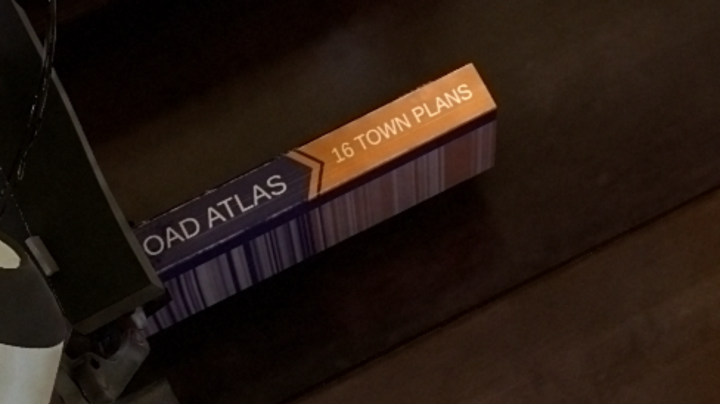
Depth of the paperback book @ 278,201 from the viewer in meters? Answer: 1.50 meters.
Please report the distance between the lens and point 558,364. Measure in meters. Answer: 1.62 meters.
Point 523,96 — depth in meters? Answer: 1.66 meters.
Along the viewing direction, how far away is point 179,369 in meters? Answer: 1.63 meters.
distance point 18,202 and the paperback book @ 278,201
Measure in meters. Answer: 0.19 meters.
